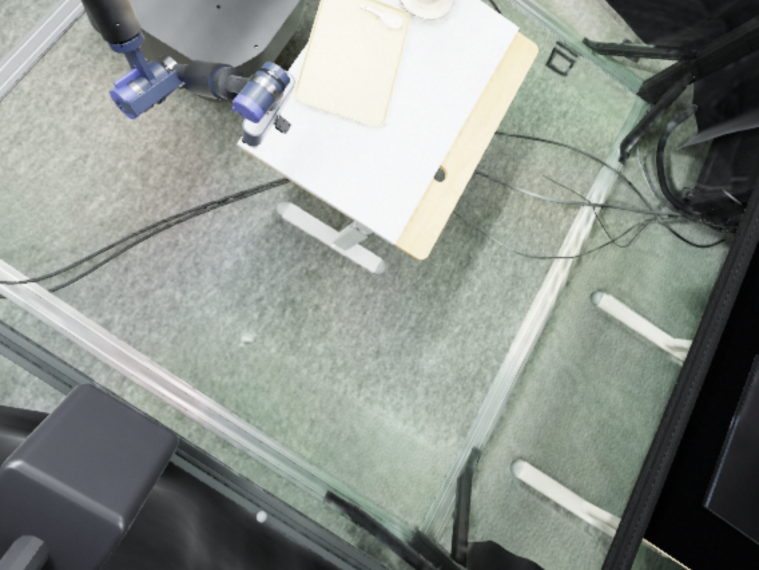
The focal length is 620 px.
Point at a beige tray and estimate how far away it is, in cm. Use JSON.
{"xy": [357, 54], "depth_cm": 175.8}
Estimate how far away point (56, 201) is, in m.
2.024
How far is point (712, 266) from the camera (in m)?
2.713
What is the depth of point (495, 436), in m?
2.291
